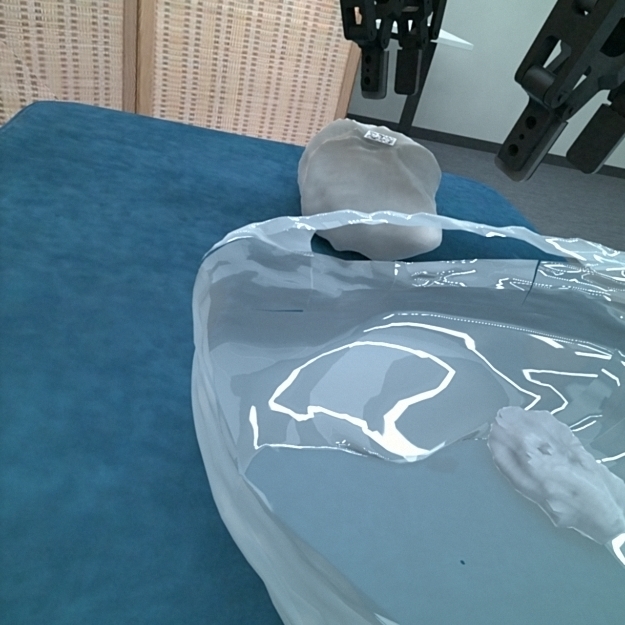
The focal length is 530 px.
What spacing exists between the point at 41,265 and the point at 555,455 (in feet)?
1.276

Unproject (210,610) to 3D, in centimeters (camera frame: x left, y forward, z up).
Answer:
(4.5, 23.2, -13.1)

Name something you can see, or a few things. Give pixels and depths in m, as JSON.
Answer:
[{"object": "crumpled wad", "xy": [525, 461], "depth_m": 0.310}]

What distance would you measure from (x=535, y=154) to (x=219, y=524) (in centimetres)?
25.1

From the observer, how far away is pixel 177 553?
25.0 centimetres

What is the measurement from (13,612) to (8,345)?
17.3cm

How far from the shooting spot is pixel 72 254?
0.435 meters

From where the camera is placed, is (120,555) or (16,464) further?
(16,464)

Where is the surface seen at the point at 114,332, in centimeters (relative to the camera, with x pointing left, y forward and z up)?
(13.9, 36.8, -1.4)

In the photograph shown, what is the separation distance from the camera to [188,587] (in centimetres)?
23.8

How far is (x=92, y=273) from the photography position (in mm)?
420

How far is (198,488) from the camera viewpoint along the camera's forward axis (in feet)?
0.922

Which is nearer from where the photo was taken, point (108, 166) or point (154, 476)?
point (154, 476)

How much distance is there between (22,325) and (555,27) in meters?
0.352

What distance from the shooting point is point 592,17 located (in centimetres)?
22.0

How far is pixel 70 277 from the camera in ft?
1.343

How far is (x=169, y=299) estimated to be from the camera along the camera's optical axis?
0.414 m

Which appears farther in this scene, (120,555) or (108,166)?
(108,166)
